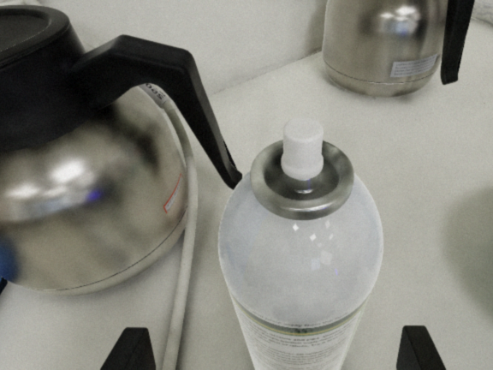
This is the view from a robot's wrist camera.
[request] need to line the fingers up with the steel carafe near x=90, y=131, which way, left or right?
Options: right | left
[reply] left
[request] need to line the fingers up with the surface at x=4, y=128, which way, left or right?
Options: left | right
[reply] left
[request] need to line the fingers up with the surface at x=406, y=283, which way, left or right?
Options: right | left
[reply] right
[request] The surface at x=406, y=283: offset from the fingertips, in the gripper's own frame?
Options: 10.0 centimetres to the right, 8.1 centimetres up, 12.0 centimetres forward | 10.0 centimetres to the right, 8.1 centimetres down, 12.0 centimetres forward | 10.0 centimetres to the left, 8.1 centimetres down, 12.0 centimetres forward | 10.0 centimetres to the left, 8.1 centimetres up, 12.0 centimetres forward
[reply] 10.0 centimetres to the right, 8.1 centimetres down, 12.0 centimetres forward
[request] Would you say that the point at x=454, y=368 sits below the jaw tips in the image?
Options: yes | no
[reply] yes
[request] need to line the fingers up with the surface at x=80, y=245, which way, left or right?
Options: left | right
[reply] left
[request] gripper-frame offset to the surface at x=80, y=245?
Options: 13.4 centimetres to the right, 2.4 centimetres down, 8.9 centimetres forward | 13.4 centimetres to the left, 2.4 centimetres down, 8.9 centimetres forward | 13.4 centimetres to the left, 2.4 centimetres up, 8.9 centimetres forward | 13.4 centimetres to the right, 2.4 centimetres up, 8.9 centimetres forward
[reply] 13.4 centimetres to the left, 2.4 centimetres down, 8.9 centimetres forward
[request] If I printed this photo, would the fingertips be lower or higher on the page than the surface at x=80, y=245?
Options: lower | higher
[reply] lower
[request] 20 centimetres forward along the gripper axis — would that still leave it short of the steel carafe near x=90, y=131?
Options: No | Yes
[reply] No
